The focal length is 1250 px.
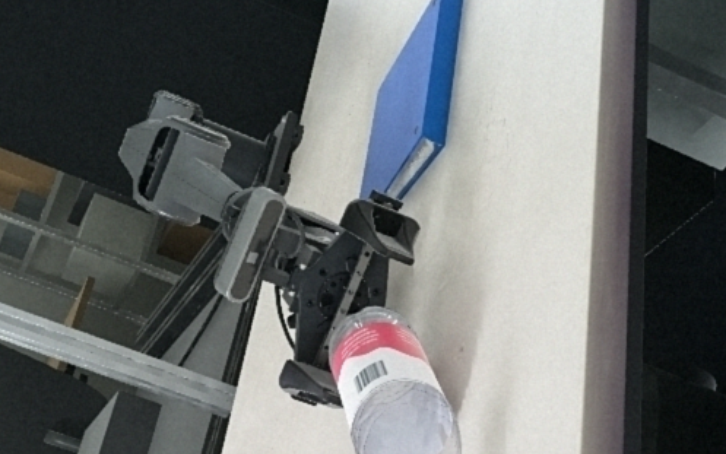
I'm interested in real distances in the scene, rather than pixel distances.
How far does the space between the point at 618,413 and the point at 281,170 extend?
3.039 feet

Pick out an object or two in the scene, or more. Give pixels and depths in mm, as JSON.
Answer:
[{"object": "blue binder", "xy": [411, 98], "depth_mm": 1057}, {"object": "water bottle", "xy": [402, 391], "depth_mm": 725}]

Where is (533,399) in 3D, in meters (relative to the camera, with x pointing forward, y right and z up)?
(0.671, 0.091, -0.092)

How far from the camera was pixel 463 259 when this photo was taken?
852mm

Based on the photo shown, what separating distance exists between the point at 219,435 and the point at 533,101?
2.460ft

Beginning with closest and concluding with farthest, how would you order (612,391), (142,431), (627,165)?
(612,391)
(627,165)
(142,431)

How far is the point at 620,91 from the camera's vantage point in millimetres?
758

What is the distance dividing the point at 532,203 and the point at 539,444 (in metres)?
0.18

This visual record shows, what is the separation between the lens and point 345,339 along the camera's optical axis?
820mm

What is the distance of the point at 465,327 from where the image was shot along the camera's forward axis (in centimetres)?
80.2

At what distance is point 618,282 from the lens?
67.5 cm

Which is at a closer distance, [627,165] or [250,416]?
[627,165]

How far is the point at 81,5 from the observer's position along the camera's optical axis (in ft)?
6.37

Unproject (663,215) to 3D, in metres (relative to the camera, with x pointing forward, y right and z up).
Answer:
(2.142, 0.506, 0.019)

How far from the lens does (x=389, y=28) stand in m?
1.32

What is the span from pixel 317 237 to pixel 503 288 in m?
0.25

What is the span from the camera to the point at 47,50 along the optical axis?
2035 millimetres

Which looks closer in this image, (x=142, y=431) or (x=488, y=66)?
(x=488, y=66)
